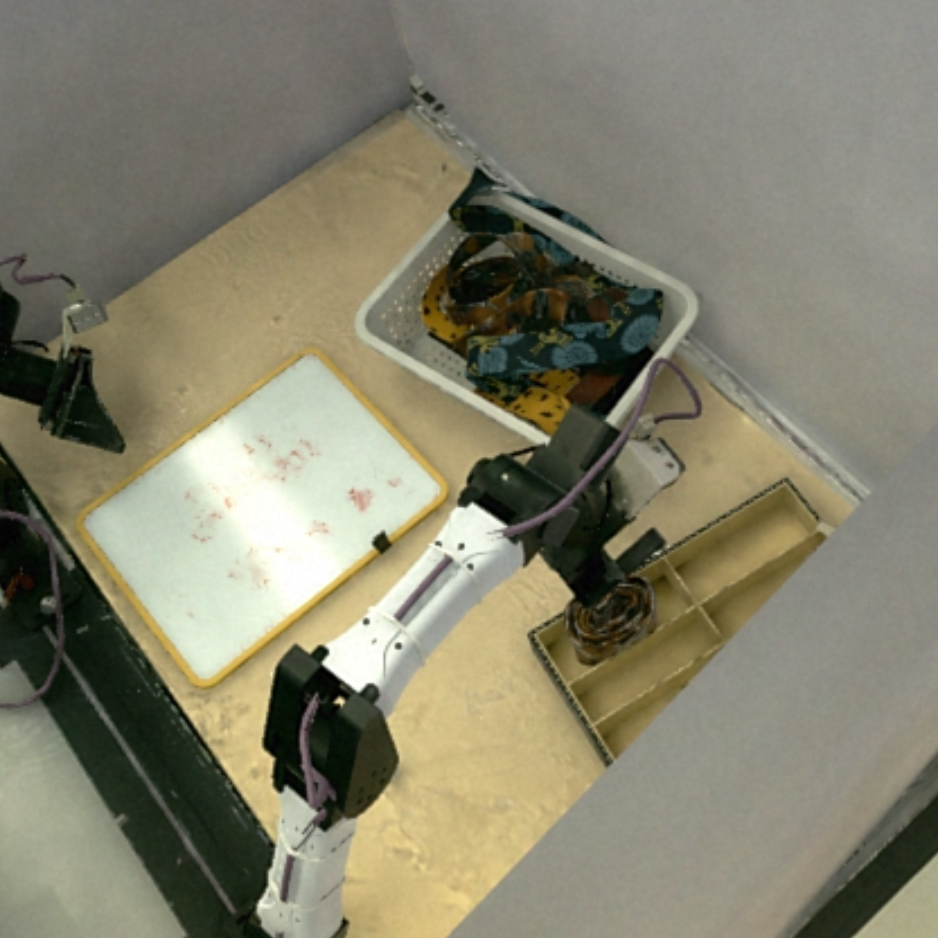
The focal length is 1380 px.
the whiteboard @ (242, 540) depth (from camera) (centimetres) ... 160
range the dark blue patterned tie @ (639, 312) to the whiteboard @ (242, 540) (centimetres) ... 53
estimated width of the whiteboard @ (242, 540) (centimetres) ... 36
